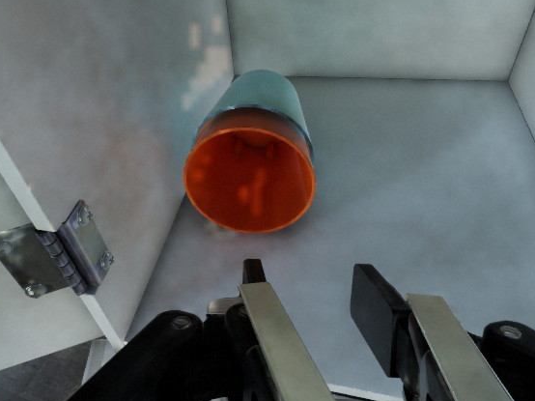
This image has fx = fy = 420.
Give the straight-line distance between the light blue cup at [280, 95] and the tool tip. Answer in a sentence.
The light blue cup at [280, 95] sits 136 mm from the gripper's fingertips.

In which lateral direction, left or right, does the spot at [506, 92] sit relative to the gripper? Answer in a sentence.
The side of the gripper that the spot at [506, 92] is on is the right.

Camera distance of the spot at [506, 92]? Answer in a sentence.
The distance from the camera to the spot at [506, 92] is 344 mm.

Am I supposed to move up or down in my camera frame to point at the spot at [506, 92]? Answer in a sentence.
To line up on the spot at [506, 92], the camera view shows the gripper should go up.

